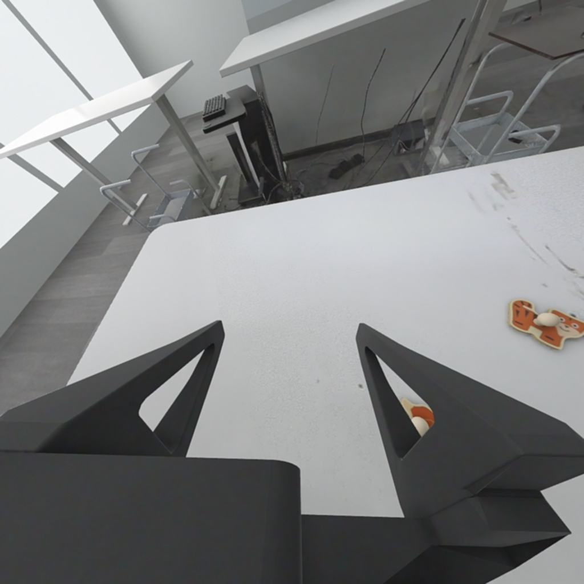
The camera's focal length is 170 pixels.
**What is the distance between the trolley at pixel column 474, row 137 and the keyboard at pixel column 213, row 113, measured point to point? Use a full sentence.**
A string stretched from the trolley at pixel column 474, row 137 to the keyboard at pixel column 213, row 113 would measure 145.0 centimeters.

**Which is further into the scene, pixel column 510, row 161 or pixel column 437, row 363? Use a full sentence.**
As for pixel column 510, row 161 and pixel column 437, row 363, the farther away is pixel column 510, row 161.

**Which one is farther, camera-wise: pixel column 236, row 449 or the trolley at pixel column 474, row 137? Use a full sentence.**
Between pixel column 236, row 449 and the trolley at pixel column 474, row 137, the one lying at greater depth is the trolley at pixel column 474, row 137.

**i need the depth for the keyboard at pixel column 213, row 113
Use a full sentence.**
As far as I can tell, the keyboard at pixel column 213, row 113 is 91.2 centimeters from the camera.

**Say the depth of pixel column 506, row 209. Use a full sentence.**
The distance between the lens and pixel column 506, row 209 is 23.3 centimeters.

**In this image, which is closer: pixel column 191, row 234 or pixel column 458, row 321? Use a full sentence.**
Depth-wise, of pixel column 191, row 234 and pixel column 458, row 321, the nearer is pixel column 458, row 321.

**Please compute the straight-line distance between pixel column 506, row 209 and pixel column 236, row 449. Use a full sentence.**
The segment joining pixel column 506, row 209 and pixel column 236, row 449 has a length of 44.7 centimeters.

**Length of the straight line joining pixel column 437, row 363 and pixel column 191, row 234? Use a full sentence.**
A straight line from pixel column 437, row 363 to pixel column 191, row 234 would be 42.8 centimeters long.

